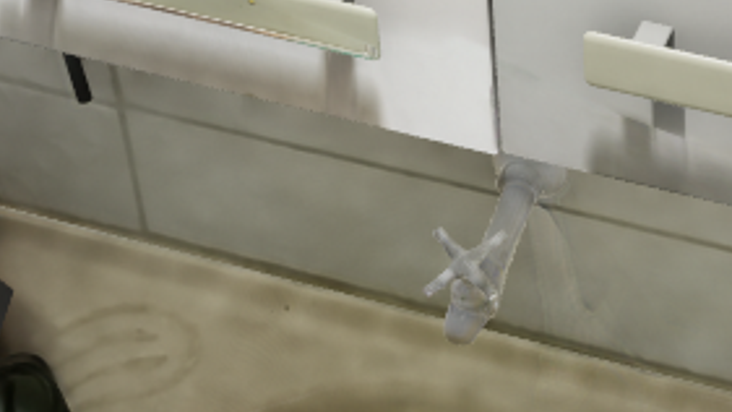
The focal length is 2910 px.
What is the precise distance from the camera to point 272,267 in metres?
2.138

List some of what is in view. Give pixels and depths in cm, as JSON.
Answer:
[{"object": "tap", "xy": [524, 183], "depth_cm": 192.1}]

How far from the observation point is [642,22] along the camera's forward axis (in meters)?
1.361

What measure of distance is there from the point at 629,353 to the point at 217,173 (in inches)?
12.63

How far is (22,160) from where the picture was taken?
7.117 ft

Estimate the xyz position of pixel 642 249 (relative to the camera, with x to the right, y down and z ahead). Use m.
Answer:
(0.187, 0.029, 1.964)

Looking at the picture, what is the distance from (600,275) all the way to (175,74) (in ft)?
1.824

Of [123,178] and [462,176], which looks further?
[123,178]

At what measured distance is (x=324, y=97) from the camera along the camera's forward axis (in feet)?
4.884

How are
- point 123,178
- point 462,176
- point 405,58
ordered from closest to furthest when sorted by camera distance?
point 405,58 < point 462,176 < point 123,178

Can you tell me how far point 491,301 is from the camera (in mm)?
1847

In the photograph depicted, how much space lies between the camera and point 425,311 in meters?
2.103

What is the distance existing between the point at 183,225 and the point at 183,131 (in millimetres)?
100

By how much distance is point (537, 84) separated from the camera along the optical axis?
1.418 meters

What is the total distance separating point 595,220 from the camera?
1963 mm

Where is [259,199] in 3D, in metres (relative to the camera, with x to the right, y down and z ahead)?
(-0.076, -0.005, 2.091)

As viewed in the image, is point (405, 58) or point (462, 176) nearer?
point (405, 58)

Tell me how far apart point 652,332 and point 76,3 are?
2.107ft
